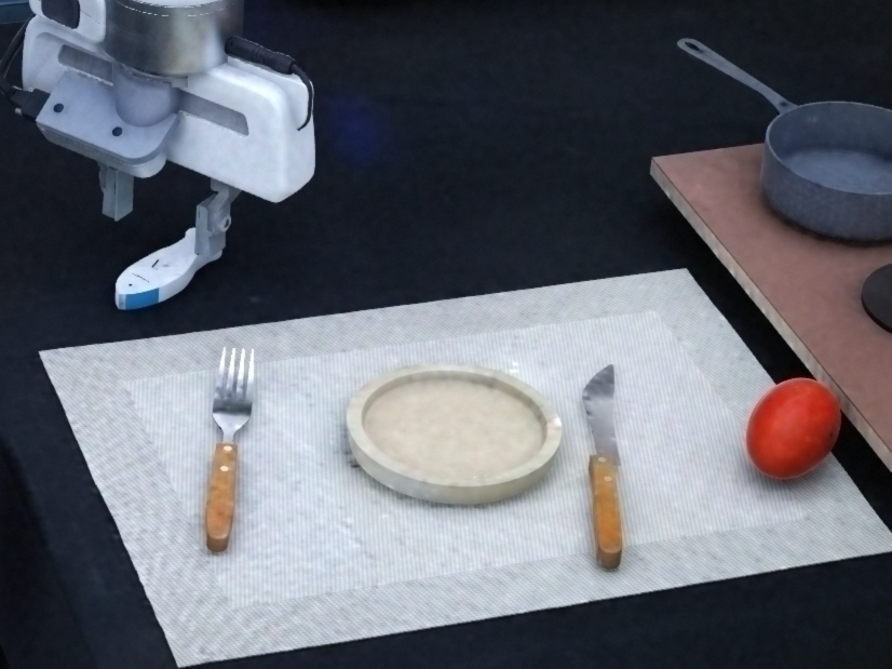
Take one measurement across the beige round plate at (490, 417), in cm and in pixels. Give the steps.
Physical size ~ 12.7 cm
Opposite edges: (347, 433), (561, 433)
Size in the image = 561 - 347 = 214 px
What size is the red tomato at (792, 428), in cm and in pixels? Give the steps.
Physical size ~ 6.4 cm
Opposite edges: (755, 466), (830, 391)
Size in the image = sqrt((830 - 755)**2 + (466 - 391)**2) = 106 px
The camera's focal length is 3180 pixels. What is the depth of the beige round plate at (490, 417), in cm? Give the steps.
Depth = focal length * physical size / size in the image = 3180 * 12.7 / 214 = 188.7 cm
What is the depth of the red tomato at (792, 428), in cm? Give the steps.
Depth = focal length * physical size / size in the image = 3180 * 6.4 / 106 = 192.0 cm
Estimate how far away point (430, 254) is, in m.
2.086
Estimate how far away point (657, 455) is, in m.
1.906
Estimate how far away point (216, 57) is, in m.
1.908
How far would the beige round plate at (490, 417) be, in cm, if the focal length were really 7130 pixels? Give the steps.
Depth = focal length * physical size / size in the image = 7130 * 12.7 / 214 = 423.1 cm
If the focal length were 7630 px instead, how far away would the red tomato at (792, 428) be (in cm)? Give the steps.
Depth = focal length * physical size / size in the image = 7630 * 6.4 / 106 = 460.7 cm
